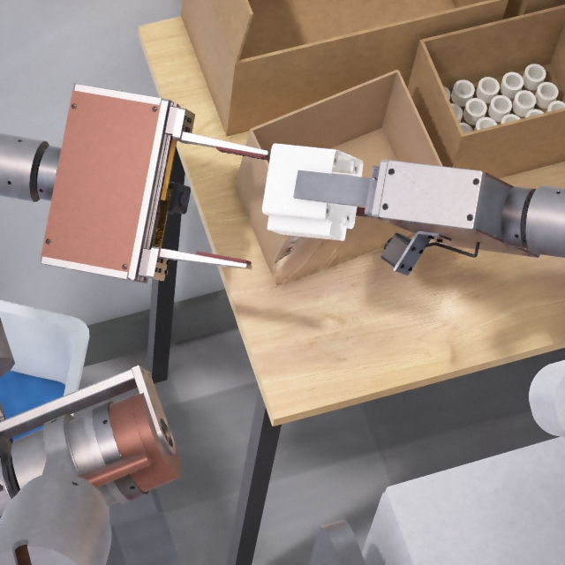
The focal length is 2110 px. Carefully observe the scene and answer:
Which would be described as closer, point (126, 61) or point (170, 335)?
point (126, 61)

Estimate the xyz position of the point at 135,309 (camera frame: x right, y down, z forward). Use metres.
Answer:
(-0.188, 0.034, 2.696)

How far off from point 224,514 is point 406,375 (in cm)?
81.6

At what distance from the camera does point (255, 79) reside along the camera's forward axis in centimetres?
195.2

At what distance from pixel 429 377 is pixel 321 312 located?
0.116m

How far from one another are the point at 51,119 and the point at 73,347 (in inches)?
9.50

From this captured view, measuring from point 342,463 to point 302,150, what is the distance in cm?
113.6

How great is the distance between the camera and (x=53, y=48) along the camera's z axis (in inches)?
82.80

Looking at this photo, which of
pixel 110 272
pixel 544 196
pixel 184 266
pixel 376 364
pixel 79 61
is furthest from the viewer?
pixel 184 266

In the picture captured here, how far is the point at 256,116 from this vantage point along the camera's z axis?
79.36 inches

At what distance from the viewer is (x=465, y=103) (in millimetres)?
2058

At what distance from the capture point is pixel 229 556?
2.519 m

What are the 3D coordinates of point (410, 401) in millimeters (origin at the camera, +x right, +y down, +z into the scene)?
(169, 157, 2791)

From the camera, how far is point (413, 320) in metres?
1.958

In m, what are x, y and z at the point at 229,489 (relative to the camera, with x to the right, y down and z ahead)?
(-0.069, 0.266, 2.713)

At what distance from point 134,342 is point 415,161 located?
864mm

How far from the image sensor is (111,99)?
1736 mm

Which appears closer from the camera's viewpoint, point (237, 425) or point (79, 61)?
point (79, 61)

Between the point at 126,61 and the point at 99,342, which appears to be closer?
the point at 126,61

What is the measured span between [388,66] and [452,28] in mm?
72

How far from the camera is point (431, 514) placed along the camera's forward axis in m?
1.300

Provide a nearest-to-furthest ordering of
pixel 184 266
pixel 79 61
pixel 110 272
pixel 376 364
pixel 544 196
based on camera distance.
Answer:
1. pixel 544 196
2. pixel 110 272
3. pixel 376 364
4. pixel 79 61
5. pixel 184 266

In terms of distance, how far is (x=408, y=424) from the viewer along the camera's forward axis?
9.107ft
